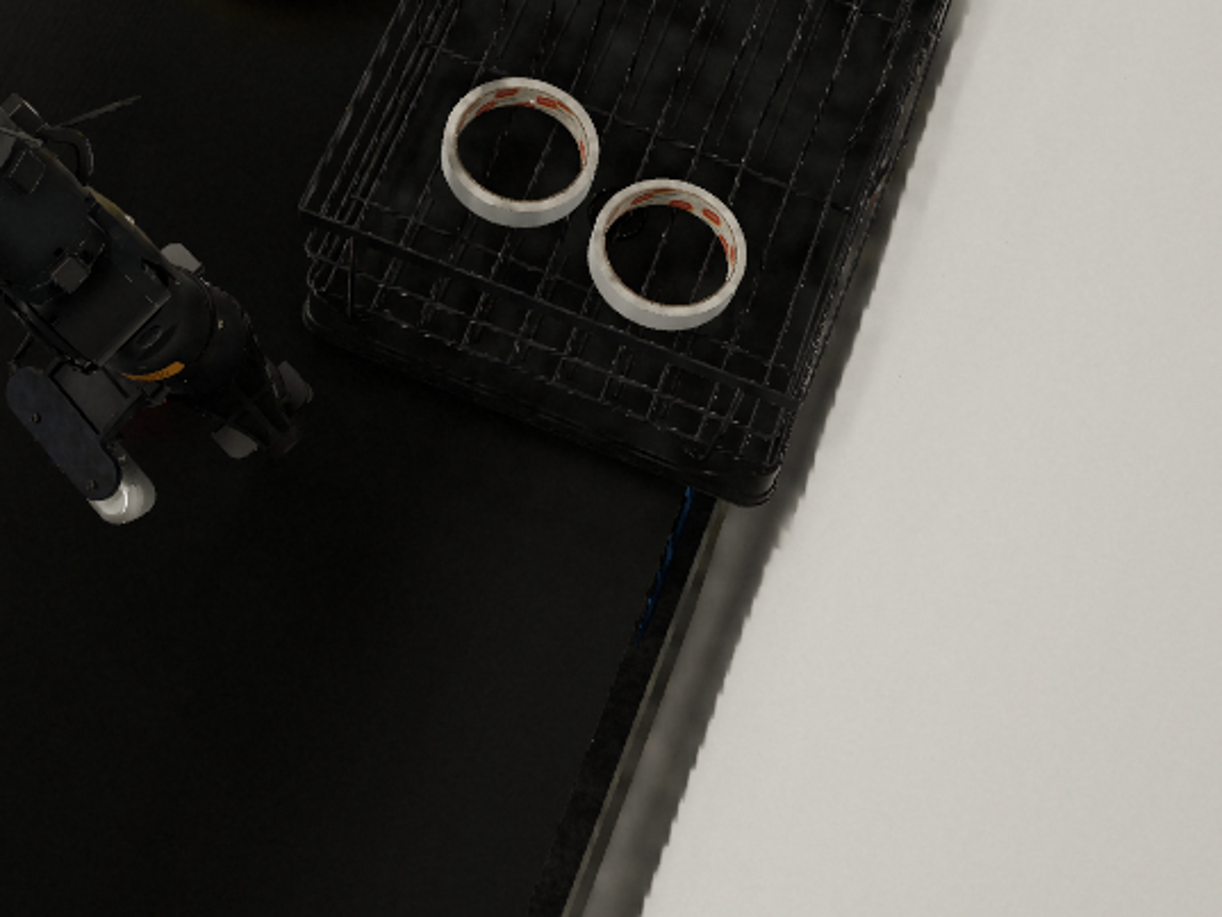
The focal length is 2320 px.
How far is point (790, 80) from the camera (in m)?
1.461
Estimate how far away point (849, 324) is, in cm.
148.3
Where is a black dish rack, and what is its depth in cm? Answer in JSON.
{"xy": [790, 26], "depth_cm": 147.9}
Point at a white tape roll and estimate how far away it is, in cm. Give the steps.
Pixel: (588, 153)
Edge pixels: (442, 152), (597, 152)
Span in the image = 597 − 442 = 155 px
True span ≈ 9.2 cm
Distance = focal length × true span ÷ span in the image = 2320 × 9.2 ÷ 155 = 137.7 cm
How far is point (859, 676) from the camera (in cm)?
81.1
